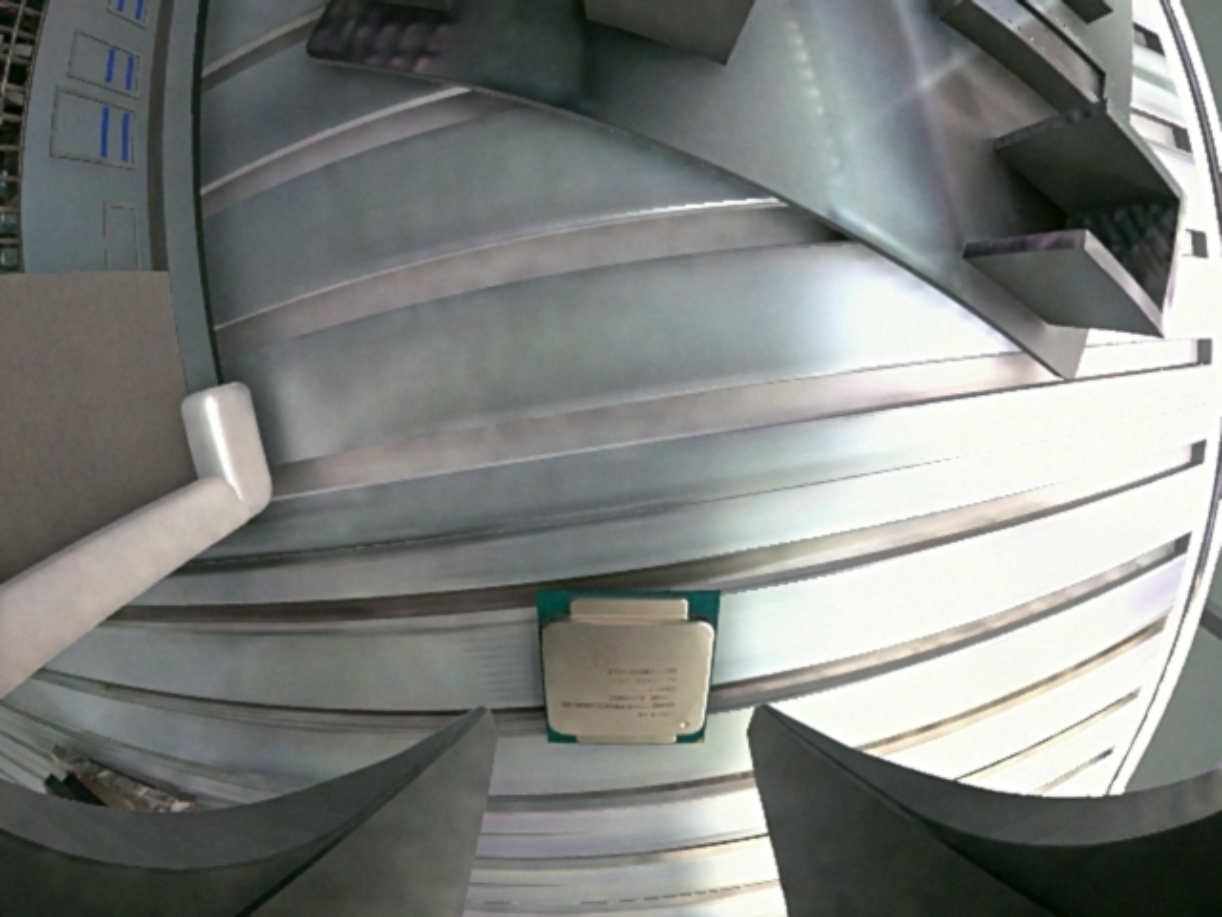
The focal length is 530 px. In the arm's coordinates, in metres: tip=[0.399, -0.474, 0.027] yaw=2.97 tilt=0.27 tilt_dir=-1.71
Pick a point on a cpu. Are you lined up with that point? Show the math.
Cpu: pixel (619, 684)
Spot straight below the gripper: (622, 665)
Error right in the picture ≈ -0.001 m
Error up in the picture ≈ -0.007 m
Picture right, in the arm's axes = (cos(yaw), sin(yaw)) = (cos(2.97), sin(2.97)) = (-0.985, 0.171)
Picture up, in the arm's axes = (-sin(yaw), cos(yaw)) = (-0.171, -0.985)
Move = error right × picture right + error up × picture up = -0.001 × (-0.985, 0.171) + (-0.007) × (-0.171, -0.985) = (0.002, 0.007) m
Target = tip + move = (0.399, -0.474) + (0.002, 0.007) = (0.401, -0.467) m
Distance to move = √(0.002² + 0.007²) = 0.007 m
Lined up (within 0.02 m)? 0.007 < 0.02, so yes
